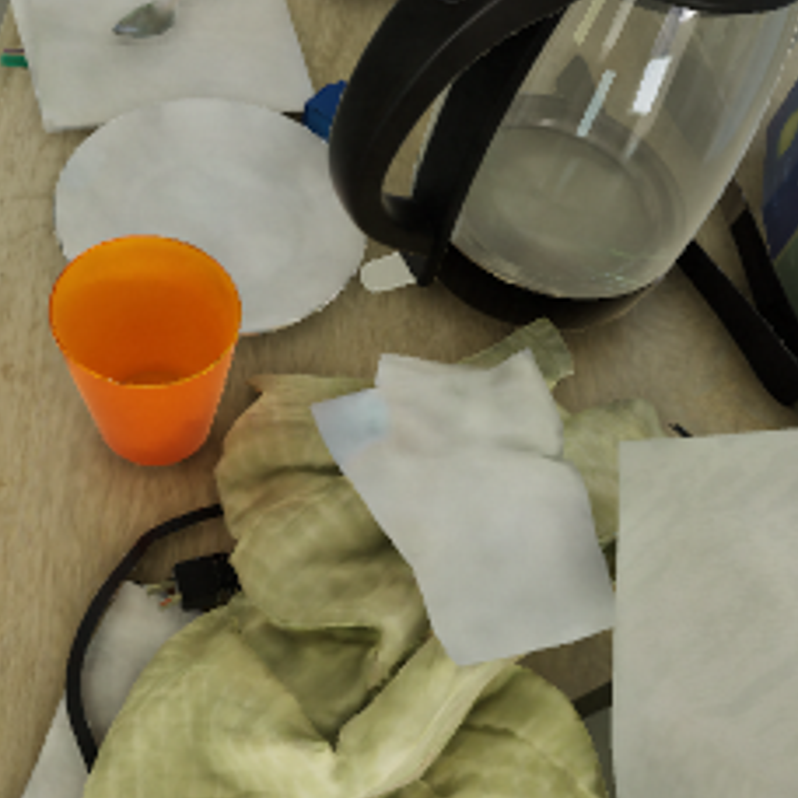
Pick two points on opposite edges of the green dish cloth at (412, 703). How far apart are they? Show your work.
Actual size ≈ 17.1 cm
Endpoints: (196, 618), (601, 778)
Size in the image = sqrt((601 - 196)^2 + (778 - 618)^2) = 435 px
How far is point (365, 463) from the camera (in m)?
0.34
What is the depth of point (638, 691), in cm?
21.0
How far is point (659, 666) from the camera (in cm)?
20.8
